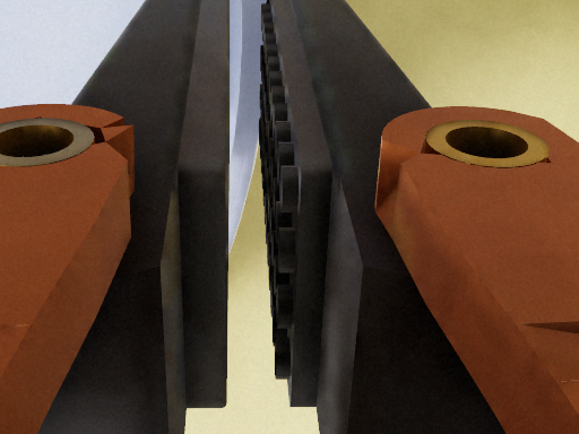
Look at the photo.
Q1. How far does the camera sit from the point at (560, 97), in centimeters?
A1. About 20.0 cm.

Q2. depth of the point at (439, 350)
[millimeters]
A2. The depth is 40 mm.

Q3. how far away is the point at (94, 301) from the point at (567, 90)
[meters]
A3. Around 0.187 m.

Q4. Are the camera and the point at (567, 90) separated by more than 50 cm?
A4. nope

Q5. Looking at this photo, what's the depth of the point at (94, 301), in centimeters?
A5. Roughly 3.2 cm.

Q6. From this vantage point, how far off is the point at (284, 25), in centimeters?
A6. About 7.9 cm.

